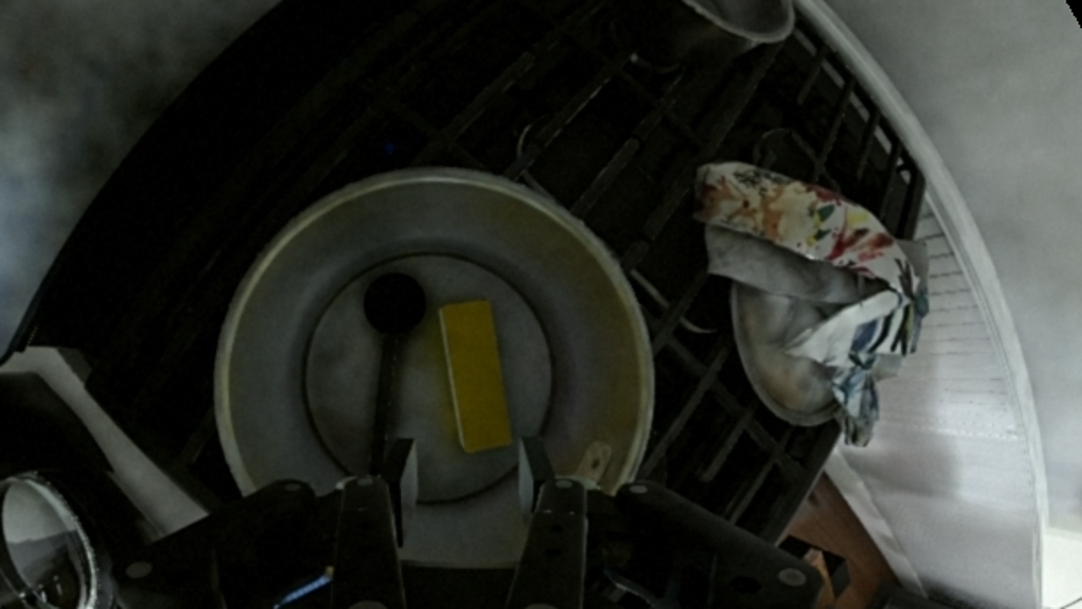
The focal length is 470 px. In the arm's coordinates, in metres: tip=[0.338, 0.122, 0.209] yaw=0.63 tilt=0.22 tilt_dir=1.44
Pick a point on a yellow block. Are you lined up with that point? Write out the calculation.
Yellow block: pixel (463, 331)
Going straight down, the gripper lands at: (444, 418)
Offset right in the picture ≈ 0.009 m
Offset up in the picture ≈ 0.052 m
Picture right, in the arm's axes = (cos(yaw), sin(yaw)) = (cos(0.63), sin(0.63)) = (0.808, 0.589)
Picture up, in the arm's axes = (-sin(yaw), cos(yaw)) = (-0.589, 0.808)
Move = offset right × picture right + offset up × picture up = 0.009 × (0.808, 0.589) + 0.052 × (-0.589, 0.808) = (-0.023, 0.047) m
Goal = tip + move = (0.338, 0.122) + (-0.023, 0.047) = (0.315, 0.169) m
Distance to move = √((-0.023)² + 0.047²) = 0.052 m
Lined up (within 0.02 m)? 0.052 ≥ 0.02, so no
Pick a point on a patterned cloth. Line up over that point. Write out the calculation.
Patterned cloth: pixel (817, 229)
Going straight down, the gripper lands at: (444, 418)
Offset right in the picture ≈ 0.244 m
Offset up in the picture ≈ 0.121 m
Picture right, in the arm's axes = (cos(yaw), sin(yaw)) = (cos(0.63), sin(0.63)) = (0.808, 0.589)
Picture up, in the arm's axes = (-sin(yaw), cos(yaw)) = (-0.589, 0.808)
Move = offset right × picture right + offset up × picture up = 0.244 × (0.808, 0.589) + 0.121 × (-0.589, 0.808) = (0.126, 0.241) m
Goal = tip + move = (0.338, 0.122) + (0.126, 0.241) = (0.464, 0.363) m
Distance to move = √(0.126² + 0.241²) = 0.272 m
Lined up before moving (within 0.02 m)? 0.272 ≥ 0.02, so no
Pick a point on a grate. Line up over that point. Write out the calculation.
Grate: pixel (317, 97)
Going straight down, the gripper lands at: (444, 418)
Offset right in the picture ≈ -0.088 m
Offset up in the picture ≈ 0.213 m
Picture right, in the arm's axes = (cos(yaw), sin(yaw)) = (cos(0.63), sin(0.63)) = (0.808, 0.589)
Picture up, in the arm's axes = (-sin(yaw), cos(yaw)) = (-0.589, 0.808)
Move = offset right × picture right + offset up × picture up = -0.088 × (0.808, 0.589) + 0.213 × (-0.589, 0.808) = (-0.197, 0.120) m
Goal = tip + move = (0.338, 0.122) + (-0.197, 0.120) = (0.141, 0.242) m
Distance to move = √((-0.197)² + 0.120²) = 0.231 m
Lined up before moving (within 0.02 m)? 0.231 ≥ 0.02, so no
